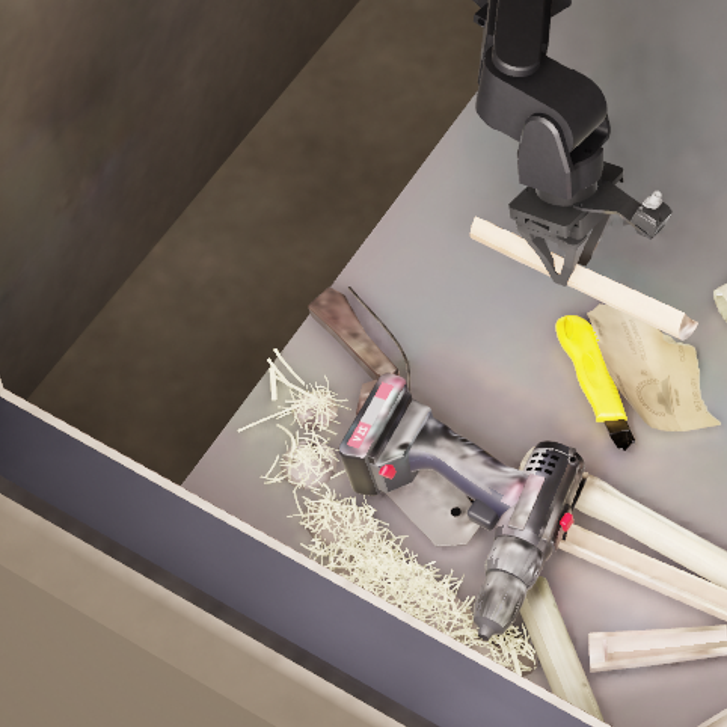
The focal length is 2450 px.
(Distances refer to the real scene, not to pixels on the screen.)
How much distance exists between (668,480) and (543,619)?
199 millimetres

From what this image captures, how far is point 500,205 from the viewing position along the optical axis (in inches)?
97.43

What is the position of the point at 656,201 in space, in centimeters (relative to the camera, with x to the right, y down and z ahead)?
(26.2, -14.5, 218.5)

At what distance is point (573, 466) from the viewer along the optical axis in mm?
2215

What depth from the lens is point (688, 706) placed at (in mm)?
2165

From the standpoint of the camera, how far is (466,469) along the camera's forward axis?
2.23 meters

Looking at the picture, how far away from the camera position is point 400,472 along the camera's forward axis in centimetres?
225.6

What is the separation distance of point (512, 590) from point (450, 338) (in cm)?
32.7

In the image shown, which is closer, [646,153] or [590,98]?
[590,98]

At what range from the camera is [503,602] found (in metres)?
2.15

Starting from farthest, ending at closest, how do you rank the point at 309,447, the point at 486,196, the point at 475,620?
the point at 486,196, the point at 309,447, the point at 475,620

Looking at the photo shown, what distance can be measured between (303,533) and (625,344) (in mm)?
363

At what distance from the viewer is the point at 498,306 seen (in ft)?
7.90

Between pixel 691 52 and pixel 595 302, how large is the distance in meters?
0.33

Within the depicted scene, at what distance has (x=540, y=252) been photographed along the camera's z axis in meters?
2.27

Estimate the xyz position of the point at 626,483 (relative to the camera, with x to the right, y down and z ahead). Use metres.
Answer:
(0.246, 0.112, 2.291)

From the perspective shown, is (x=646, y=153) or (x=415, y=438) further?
(x=646, y=153)
